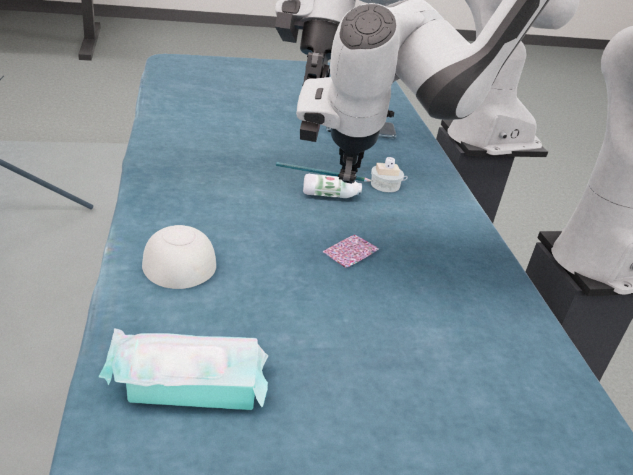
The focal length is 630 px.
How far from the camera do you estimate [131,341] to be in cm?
76.7

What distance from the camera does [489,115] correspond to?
1.415 m

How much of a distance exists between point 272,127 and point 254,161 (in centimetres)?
18.0

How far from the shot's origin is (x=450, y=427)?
77.0 centimetres

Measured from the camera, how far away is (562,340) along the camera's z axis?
3.058 ft

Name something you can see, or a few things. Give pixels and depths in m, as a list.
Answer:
- pink patterned rectangle (359, 250): 1.059 m

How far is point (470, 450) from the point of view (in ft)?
2.442

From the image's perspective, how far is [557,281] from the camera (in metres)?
1.099

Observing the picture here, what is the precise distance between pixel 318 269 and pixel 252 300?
133 mm

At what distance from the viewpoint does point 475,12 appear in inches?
53.65

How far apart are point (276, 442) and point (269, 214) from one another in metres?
0.491

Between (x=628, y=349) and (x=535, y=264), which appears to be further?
(x=628, y=349)

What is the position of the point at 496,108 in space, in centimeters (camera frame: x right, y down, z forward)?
(40.2, -28.9, 141.2)

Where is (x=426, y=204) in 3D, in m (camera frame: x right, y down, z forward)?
(0.214, -0.064, 1.224)

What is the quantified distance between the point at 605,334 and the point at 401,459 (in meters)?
0.589

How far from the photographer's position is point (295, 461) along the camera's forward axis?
0.703 meters

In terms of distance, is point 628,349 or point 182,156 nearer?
point 182,156

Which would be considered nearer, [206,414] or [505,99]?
[206,414]
